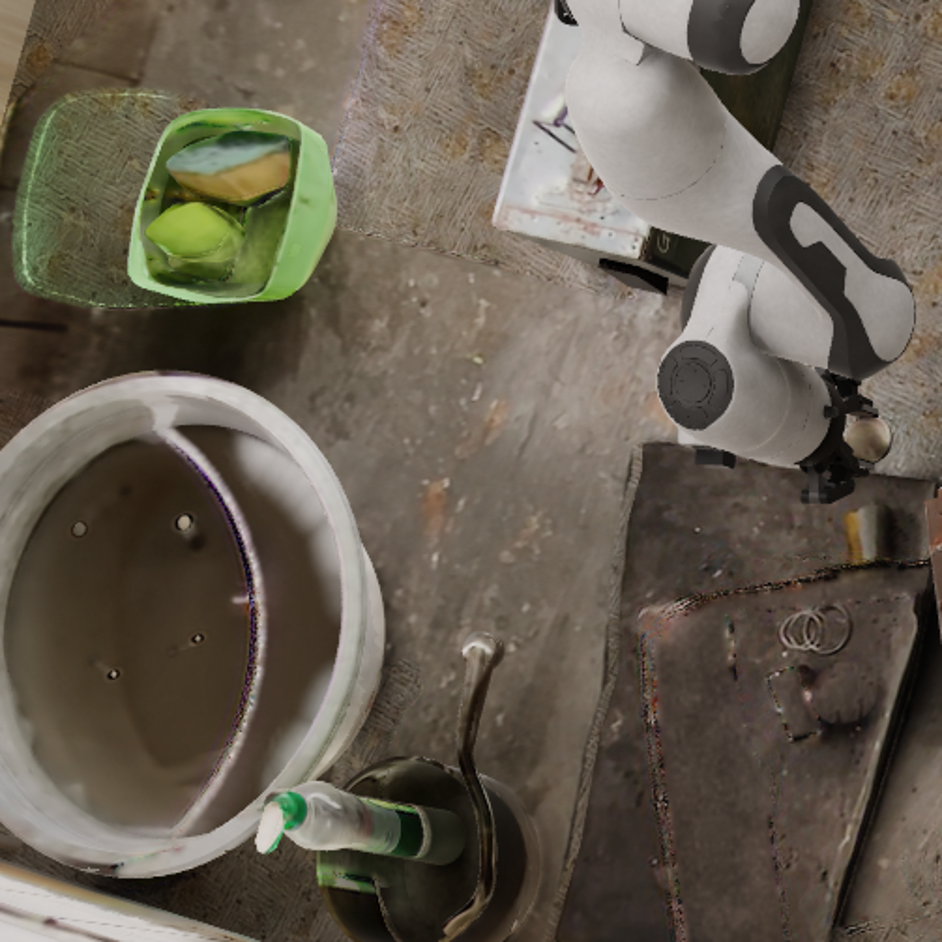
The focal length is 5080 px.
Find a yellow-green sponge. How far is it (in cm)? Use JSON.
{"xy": [184, 240], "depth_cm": 474.4}
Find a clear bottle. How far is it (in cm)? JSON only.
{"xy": [409, 839], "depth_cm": 447.3}
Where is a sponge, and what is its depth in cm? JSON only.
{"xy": [248, 178], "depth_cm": 472.0}
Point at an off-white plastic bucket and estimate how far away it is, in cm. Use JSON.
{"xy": [152, 557], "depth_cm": 465.0}
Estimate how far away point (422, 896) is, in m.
4.575
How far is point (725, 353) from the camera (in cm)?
404.3
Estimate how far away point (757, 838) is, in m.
4.420
